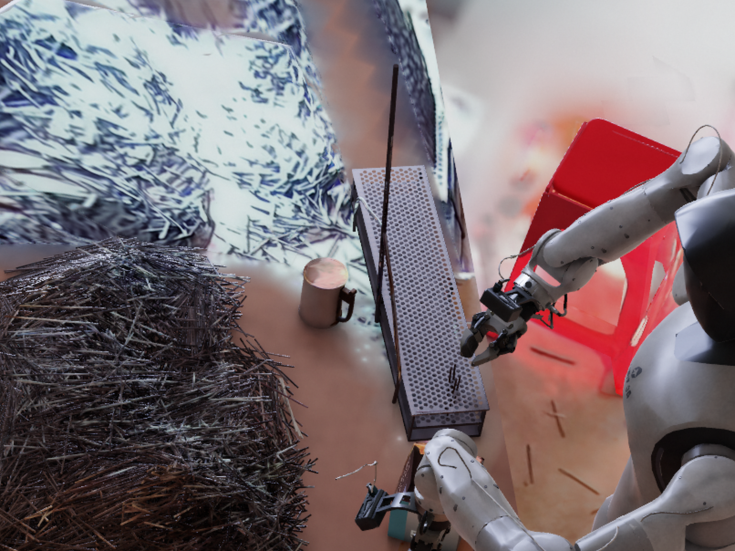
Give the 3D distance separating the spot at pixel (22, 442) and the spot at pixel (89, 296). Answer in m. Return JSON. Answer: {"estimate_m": 0.32}
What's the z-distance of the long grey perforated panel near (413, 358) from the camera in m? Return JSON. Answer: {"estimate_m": 4.55}
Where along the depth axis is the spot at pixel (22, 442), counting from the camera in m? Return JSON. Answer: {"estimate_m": 4.33}
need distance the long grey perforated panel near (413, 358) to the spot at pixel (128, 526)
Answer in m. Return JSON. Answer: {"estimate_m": 0.65}
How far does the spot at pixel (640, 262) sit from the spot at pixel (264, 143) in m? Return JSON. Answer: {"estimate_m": 0.81}
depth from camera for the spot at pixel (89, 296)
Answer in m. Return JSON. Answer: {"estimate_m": 4.51}
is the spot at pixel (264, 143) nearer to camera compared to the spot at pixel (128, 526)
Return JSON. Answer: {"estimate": false}
